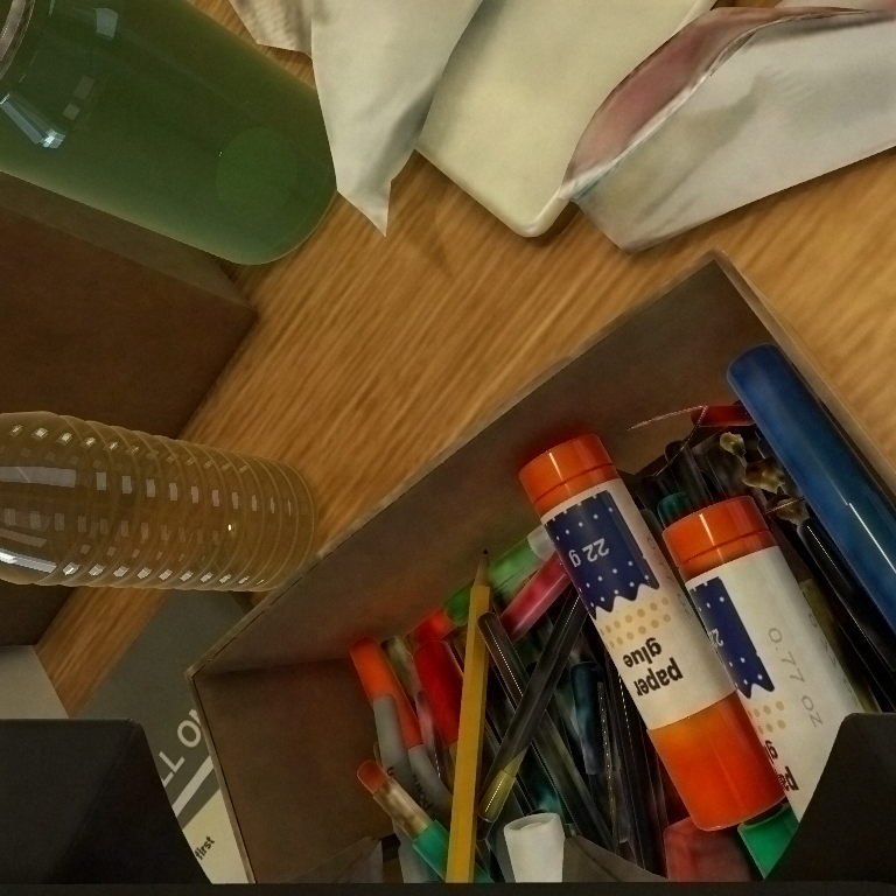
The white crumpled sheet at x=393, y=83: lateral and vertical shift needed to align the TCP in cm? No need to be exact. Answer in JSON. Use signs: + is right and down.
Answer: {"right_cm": -3, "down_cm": -10}
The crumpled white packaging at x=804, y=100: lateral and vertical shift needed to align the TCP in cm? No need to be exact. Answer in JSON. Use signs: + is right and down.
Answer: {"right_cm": 11, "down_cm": -10}
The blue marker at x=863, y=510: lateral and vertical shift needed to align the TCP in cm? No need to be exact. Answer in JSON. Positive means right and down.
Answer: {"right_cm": 10, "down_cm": -2}
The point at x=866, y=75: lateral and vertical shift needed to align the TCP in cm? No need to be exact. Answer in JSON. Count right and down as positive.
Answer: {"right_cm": 12, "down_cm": -11}
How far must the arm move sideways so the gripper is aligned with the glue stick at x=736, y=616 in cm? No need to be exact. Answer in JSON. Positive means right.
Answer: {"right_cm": 7}
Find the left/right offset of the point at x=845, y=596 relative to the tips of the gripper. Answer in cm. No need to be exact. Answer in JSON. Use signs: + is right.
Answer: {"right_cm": 10}
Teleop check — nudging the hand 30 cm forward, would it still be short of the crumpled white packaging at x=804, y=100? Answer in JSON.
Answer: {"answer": false}
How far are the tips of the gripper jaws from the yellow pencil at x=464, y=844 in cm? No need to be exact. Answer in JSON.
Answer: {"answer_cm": 11}
